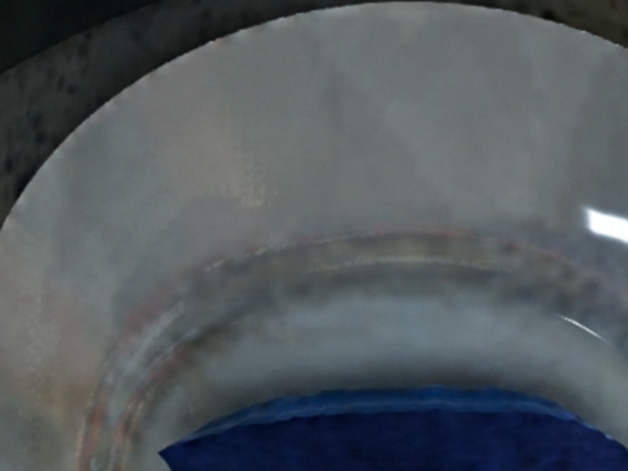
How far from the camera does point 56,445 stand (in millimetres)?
84

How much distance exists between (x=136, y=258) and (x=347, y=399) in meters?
0.04

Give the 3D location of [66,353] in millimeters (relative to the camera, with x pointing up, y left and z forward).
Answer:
(-21, 49, 79)

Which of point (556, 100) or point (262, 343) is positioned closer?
point (556, 100)

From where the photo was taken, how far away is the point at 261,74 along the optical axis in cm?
6.1

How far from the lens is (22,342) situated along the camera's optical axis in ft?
0.26

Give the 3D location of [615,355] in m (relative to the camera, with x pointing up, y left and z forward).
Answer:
(-0.020, -0.053, 0.066)

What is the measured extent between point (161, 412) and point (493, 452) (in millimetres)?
66

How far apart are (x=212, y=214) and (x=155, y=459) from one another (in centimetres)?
5.8

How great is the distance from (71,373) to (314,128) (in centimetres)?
6.6

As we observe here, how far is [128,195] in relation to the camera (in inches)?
2.74

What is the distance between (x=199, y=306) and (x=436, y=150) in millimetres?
47

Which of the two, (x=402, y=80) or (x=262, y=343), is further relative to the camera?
(x=262, y=343)

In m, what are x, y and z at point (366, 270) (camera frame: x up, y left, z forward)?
(-0.006, -0.009, 0.073)

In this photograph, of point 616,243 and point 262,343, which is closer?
point 616,243

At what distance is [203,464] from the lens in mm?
63

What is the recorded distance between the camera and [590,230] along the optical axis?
0.06 metres

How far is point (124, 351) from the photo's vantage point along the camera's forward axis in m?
0.08

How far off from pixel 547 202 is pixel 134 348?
0.245 feet

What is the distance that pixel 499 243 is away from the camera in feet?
0.21

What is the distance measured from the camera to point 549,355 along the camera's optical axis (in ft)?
0.23
